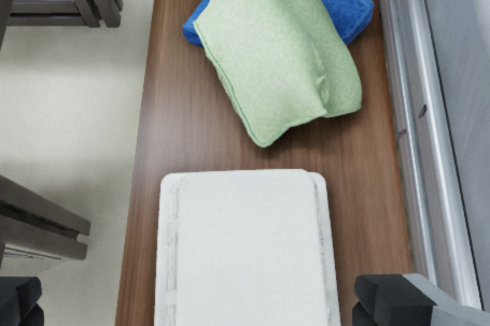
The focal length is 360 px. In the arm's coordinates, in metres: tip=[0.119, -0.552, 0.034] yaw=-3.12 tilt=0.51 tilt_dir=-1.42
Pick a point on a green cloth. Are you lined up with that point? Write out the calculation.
Green cloth: pixel (313, 68)
Where the gripper would land: (212, 296)
Offset right in the image ≈ 0.059 m
Offset up in the image ≈ 0.125 m
Image right, in the arm's axes = (cos(yaw), sin(yaw)) = (cos(-3.12), sin(-3.12)) = (-1.000, -0.022)
Image up, in the arm's axes = (-sin(yaw), cos(yaw)) = (0.022, -1.000)
Move = offset right × image right + offset up × image up = 0.059 × (-1.000, -0.022) + 0.125 × (0.022, -1.000) = (-0.056, -0.126) m
New position = tip + move = (0.119, -0.552) + (-0.056, -0.126) = (0.063, -0.678) m
Length of the move = √((-0.056)² + (-0.126)²) = 0.138 m
Lined up (within 0.02 m)? 0.138 ≥ 0.02, so no
